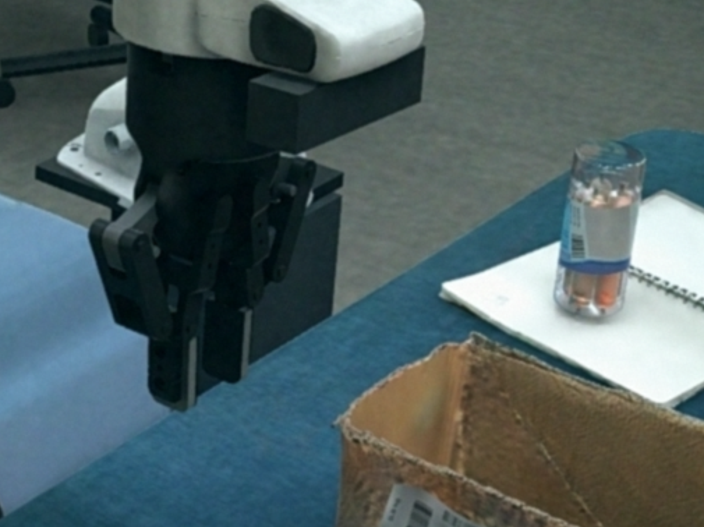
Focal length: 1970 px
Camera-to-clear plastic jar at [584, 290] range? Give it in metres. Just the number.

1.46

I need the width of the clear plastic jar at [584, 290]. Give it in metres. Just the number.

0.05

